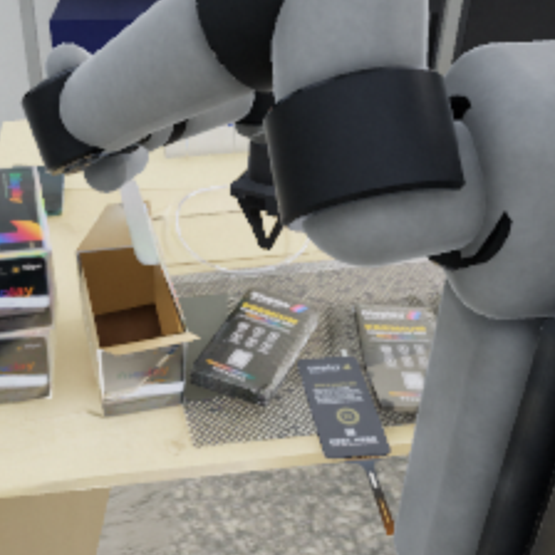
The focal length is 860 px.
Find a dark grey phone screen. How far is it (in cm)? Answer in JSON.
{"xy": [370, 467], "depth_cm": 89.3}
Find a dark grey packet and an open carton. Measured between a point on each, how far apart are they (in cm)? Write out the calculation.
Dark grey packet: at (253, 365), depth ≈ 98.8 cm
Open carton: at (144, 315), depth ≈ 111.3 cm
Difference in the image plane ≈ 13.7 cm
Depth difference = 111.3 - 98.8 = 12.5 cm
Total distance = √(difference in the image plane² + depth difference²) = √(13.7² + 12.5²) = 18.5 cm
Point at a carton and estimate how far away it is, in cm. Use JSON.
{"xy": [3, 224], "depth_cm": 92.0}
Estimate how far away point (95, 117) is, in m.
0.59
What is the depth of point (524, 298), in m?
0.45
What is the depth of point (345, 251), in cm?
43.5
